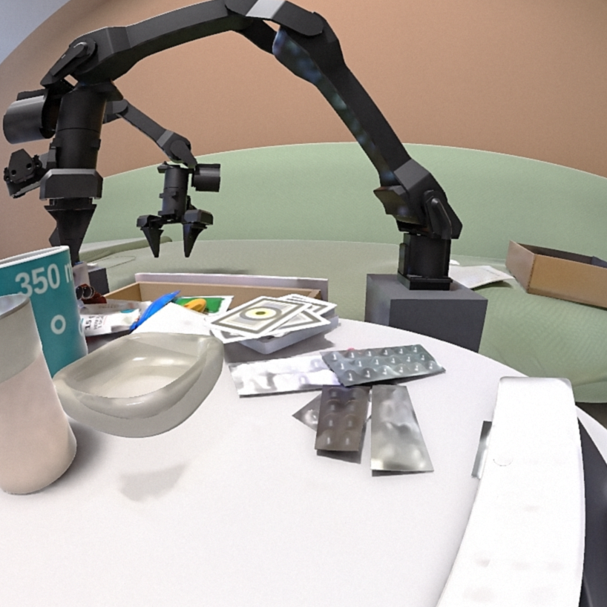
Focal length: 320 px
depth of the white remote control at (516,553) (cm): 6.0
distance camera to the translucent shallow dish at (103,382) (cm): 17.9
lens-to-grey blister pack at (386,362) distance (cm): 21.2
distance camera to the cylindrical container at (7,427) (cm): 8.3
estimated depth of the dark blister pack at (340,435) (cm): 13.8
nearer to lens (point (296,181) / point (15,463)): point (15,463)
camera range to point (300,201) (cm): 130.9
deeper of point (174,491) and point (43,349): point (43,349)
